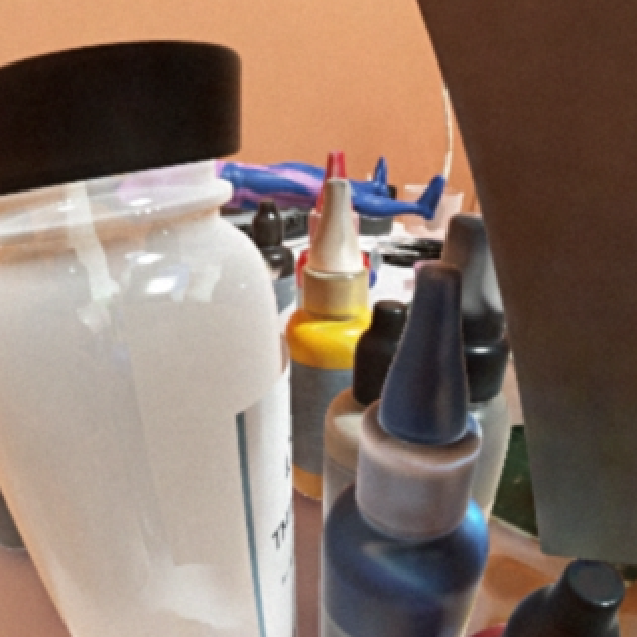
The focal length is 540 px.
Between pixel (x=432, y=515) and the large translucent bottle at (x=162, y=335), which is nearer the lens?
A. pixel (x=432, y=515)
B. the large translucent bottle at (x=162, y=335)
B

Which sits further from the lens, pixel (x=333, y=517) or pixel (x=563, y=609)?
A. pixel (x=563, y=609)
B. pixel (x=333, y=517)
B

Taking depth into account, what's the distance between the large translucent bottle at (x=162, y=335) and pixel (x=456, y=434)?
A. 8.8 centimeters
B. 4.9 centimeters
B

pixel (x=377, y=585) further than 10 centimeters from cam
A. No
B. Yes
A

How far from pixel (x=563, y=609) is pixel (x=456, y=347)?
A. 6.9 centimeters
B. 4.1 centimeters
B

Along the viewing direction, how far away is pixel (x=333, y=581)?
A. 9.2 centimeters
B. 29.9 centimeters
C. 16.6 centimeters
A

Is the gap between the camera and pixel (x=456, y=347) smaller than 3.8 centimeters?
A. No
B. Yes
A

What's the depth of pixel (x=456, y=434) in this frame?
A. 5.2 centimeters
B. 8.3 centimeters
B

